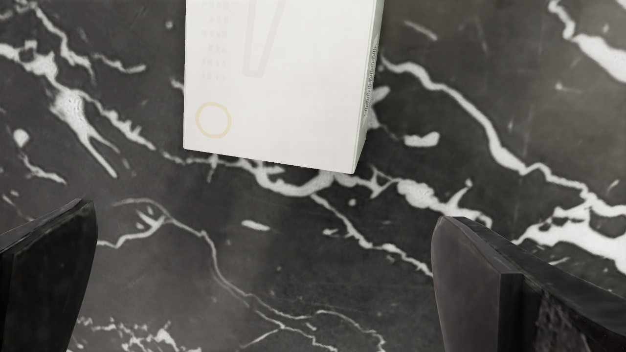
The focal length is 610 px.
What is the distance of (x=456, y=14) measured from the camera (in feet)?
0.63

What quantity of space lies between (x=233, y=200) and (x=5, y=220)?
98mm

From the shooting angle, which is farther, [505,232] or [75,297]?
[505,232]

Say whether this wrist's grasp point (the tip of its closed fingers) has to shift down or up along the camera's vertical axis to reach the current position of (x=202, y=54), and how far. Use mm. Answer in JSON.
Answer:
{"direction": "up", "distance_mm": 39}

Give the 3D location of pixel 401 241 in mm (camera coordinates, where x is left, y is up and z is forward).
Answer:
(-32, -24, 221)

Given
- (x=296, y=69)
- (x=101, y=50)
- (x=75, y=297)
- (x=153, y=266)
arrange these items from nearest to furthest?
(x=75, y=297), (x=296, y=69), (x=101, y=50), (x=153, y=266)

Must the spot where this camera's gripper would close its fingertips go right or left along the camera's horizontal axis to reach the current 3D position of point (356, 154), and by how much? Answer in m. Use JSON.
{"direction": "right", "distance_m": 0.021}

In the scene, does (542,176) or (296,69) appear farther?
(542,176)

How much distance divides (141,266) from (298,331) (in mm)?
67

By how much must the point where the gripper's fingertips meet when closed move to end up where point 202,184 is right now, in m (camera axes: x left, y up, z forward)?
(0.032, 0.002, 0.084)

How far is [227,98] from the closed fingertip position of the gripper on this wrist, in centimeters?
4.6

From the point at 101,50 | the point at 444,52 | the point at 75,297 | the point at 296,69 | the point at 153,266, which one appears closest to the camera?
the point at 75,297

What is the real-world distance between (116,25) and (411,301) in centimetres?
14.5

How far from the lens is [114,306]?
25.4cm

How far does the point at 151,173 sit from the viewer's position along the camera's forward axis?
230mm

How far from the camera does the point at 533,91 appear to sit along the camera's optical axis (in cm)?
19.5

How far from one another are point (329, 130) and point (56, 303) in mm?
85

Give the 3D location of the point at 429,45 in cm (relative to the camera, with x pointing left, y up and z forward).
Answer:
(-3.7, 4.2, 19.6)

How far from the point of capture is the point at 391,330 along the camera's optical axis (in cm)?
23.5

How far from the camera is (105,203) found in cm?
23.8

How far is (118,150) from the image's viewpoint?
229 millimetres

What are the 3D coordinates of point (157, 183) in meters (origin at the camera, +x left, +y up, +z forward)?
(0.058, -0.003, 0.231)

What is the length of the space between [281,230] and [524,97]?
96 millimetres

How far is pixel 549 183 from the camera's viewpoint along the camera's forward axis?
0.20 metres

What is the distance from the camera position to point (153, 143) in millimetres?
225

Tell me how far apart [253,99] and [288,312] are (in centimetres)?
9.9

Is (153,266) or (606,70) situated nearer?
(606,70)
